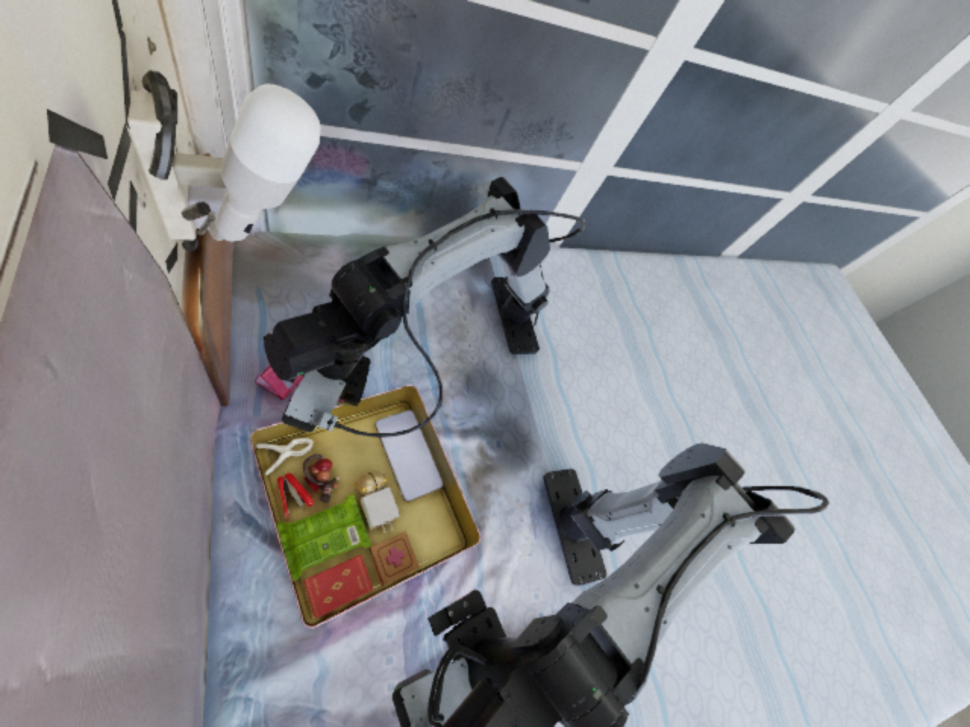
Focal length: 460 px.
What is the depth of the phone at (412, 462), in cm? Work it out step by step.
True span ≈ 7.4 cm
Opposite edges: (392, 471), (431, 455)
Span in the image = √((431 - 392)² + (471 - 455)²) = 42 px
Depth = focal length · true span / span in the image = 460 · 7.4 / 42 = 81.0 cm
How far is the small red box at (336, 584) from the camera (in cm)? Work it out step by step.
True span ≈ 5.4 cm
Opposite edges: (329, 568), (345, 603)
Span in the image = √((345 - 329)² + (603 - 568)²) = 38 px
Depth = focal length · true span / span in the image = 460 · 5.4 / 38 = 65.4 cm
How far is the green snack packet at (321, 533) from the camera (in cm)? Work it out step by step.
True span ≈ 7.1 cm
Opposite edges: (313, 513), (331, 558)
Span in the image = √((331 - 313)² + (558 - 513)²) = 48 px
Depth = focal length · true span / span in the image = 460 · 7.1 / 48 = 68.0 cm
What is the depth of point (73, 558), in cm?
28.8
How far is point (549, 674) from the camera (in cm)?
35.1
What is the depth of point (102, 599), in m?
0.325
